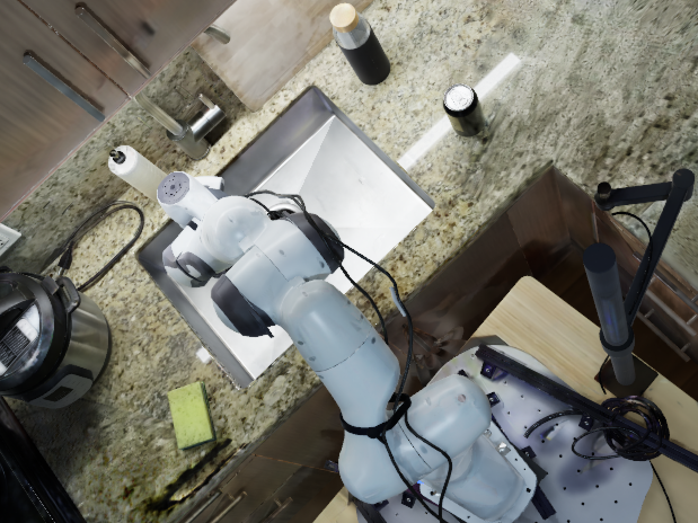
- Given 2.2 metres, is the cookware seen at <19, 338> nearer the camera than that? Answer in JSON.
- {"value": true}
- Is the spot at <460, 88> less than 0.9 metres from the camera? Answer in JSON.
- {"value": false}
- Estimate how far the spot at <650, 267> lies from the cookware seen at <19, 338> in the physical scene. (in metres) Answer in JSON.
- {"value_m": 1.09}
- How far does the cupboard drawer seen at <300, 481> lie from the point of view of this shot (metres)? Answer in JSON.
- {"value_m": 2.34}
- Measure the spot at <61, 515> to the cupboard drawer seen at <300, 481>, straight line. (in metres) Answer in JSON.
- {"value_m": 0.65}
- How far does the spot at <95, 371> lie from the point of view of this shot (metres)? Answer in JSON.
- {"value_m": 1.89}
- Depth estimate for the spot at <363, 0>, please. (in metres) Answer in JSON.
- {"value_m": 1.98}
